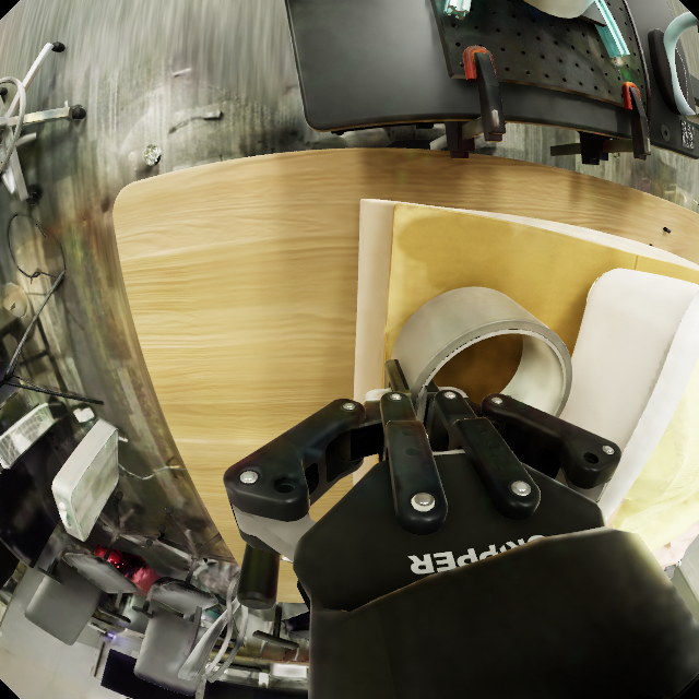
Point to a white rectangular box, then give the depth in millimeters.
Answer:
[90, 470], 1121 millimeters

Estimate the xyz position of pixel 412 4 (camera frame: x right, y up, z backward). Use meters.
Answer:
(0.065, 0.359, -0.206)

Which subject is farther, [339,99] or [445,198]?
[445,198]

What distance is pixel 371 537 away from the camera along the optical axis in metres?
0.066

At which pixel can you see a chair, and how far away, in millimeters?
(176, 589), 1271 millimeters

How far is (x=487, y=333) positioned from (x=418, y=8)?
359mm

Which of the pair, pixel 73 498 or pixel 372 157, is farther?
pixel 73 498

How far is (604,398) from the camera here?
14.1cm

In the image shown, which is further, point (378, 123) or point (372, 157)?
point (372, 157)

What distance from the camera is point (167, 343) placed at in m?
0.457

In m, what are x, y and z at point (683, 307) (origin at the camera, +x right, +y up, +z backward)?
(0.144, 0.018, -0.090)

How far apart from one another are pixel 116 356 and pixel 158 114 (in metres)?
1.022

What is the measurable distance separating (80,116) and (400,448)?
4.980ft

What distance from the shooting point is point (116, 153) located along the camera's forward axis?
0.862m

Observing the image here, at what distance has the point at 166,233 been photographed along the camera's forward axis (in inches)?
15.17

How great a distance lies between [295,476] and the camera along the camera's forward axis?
3.26 inches

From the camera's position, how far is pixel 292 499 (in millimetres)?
75

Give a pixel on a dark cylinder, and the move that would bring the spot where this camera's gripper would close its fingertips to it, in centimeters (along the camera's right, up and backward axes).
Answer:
[259,582], offset (-20.4, -44.4, -35.2)

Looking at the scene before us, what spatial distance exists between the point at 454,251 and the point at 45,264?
169.6 cm

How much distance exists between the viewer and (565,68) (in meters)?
0.219
